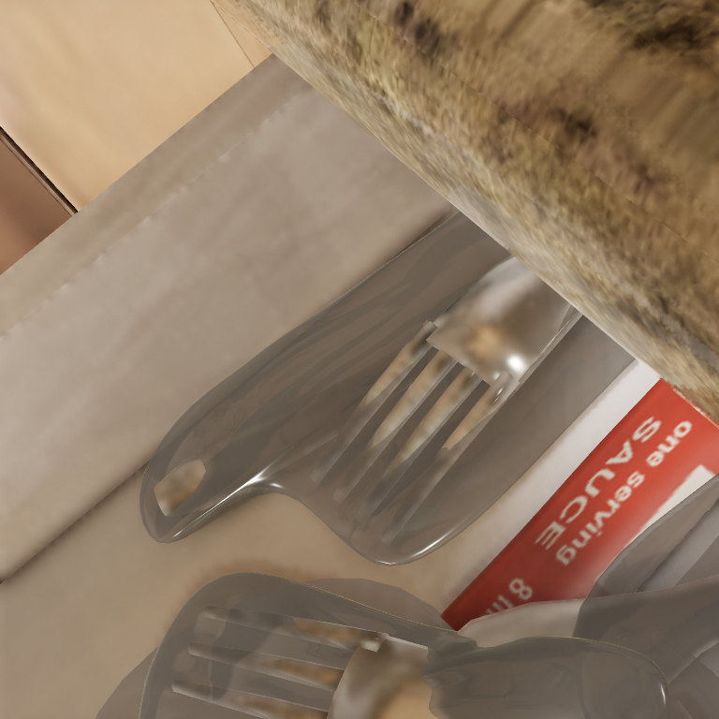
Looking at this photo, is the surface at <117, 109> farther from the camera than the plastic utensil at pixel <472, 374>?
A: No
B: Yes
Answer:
B: Yes
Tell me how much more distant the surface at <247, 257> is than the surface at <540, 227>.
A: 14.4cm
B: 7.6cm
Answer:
A: 14.4cm
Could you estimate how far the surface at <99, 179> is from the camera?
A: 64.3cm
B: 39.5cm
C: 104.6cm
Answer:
B: 39.5cm
